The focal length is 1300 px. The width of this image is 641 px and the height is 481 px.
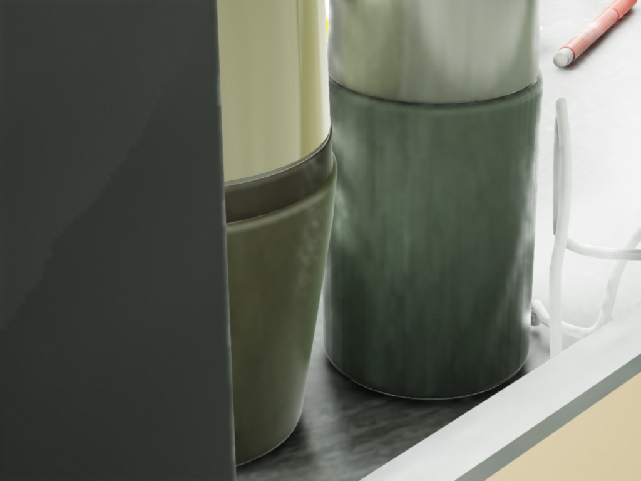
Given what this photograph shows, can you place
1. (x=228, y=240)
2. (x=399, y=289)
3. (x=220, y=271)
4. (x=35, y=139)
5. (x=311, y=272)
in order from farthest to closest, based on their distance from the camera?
(x=399, y=289) → (x=311, y=272) → (x=228, y=240) → (x=220, y=271) → (x=35, y=139)

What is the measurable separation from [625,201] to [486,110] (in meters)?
0.253

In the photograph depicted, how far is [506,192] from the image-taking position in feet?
1.641

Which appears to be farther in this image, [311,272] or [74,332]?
[311,272]

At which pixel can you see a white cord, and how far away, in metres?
(538, 317), 0.576 metres

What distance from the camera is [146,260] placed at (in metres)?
0.212

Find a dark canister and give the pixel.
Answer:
(442, 242)

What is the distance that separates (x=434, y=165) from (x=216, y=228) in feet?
0.891

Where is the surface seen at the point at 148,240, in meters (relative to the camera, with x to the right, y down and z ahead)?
(-0.028, 0.000, 0.211)

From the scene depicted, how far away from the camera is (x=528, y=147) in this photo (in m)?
0.502

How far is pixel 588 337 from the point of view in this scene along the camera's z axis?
0.375m

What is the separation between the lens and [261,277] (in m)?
0.445

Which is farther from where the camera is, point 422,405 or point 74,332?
point 422,405

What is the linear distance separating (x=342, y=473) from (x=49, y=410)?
0.294 m

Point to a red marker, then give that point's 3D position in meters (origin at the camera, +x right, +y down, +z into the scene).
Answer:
(601, 23), at (0.209, -0.161, 0.967)

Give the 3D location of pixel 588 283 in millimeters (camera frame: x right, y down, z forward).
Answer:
(129, 21, 625)

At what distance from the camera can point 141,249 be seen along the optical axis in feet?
0.692

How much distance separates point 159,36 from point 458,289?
0.323 metres

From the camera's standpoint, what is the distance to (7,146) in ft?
0.610

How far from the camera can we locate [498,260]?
0.511m
